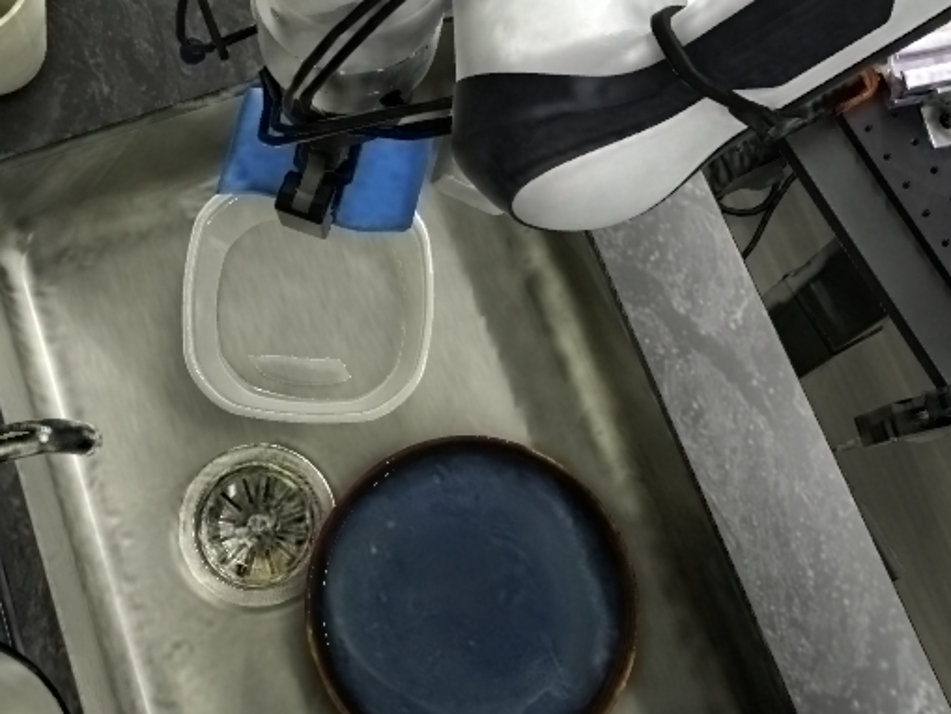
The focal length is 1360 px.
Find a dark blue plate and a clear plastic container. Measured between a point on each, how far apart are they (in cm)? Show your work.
Dark blue plate: pixel (464, 542), depth ≈ 93.7 cm
Clear plastic container: pixel (217, 384), depth ≈ 94.8 cm
Offset in the image plane ≈ 20.2 cm
Depth offset = 94.8 − 93.7 = 1.1 cm
Straight-line distance = √(offset in the image plane² + depth offset²) = √(20.2² + 1.1²) = 20.2 cm
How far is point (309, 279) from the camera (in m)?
1.01
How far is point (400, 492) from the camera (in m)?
0.95
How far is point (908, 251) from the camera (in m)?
1.01
